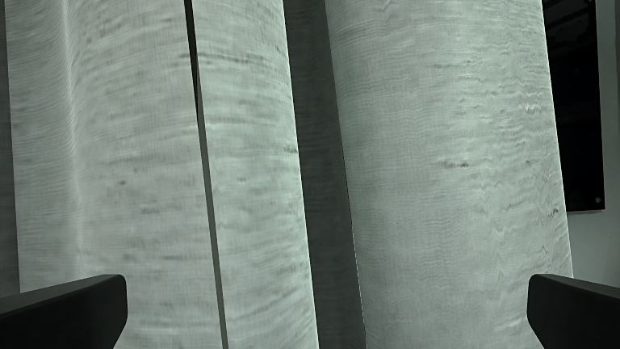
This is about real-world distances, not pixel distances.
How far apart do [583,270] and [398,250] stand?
1.851 meters

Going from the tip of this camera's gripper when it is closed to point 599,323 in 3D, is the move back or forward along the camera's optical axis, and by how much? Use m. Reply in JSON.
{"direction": "back", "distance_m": 0.021}

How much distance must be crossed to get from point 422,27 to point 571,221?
1795 mm

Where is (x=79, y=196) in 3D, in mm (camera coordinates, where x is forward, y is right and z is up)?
(160, -90, -9)

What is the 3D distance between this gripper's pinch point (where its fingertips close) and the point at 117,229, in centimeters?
8.3

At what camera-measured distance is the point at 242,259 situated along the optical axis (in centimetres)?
12.6

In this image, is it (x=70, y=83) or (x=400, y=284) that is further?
(x=400, y=284)

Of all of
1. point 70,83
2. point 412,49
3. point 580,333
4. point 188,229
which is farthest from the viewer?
point 412,49

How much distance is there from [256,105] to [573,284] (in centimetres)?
10.0

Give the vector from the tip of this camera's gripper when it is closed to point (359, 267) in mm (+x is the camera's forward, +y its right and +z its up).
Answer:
(136, 23, -24)

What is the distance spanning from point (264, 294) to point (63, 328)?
0.234 ft

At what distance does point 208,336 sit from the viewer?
0.122 metres

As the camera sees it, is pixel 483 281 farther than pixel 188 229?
Yes

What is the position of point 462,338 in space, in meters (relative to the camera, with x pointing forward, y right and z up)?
(0.197, 0.074, -0.079)

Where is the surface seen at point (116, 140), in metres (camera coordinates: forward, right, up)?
(0.134, -0.063, 0.011)

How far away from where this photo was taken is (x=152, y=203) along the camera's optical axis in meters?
0.127

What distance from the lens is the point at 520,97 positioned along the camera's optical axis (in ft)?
0.708

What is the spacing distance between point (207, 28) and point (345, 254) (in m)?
0.187

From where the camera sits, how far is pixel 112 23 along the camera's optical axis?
0.134 metres

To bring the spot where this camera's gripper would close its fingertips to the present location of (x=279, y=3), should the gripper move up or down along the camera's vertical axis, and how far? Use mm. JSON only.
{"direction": "up", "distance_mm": 94}

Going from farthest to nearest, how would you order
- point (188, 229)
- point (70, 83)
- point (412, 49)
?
point (412, 49), point (70, 83), point (188, 229)

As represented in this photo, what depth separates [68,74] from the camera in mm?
171

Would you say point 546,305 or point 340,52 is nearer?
point 546,305

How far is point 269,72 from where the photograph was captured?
0.144 metres

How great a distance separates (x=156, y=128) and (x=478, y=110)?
0.151 m

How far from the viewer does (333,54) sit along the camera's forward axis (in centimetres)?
22.0

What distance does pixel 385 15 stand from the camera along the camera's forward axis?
0.647 ft
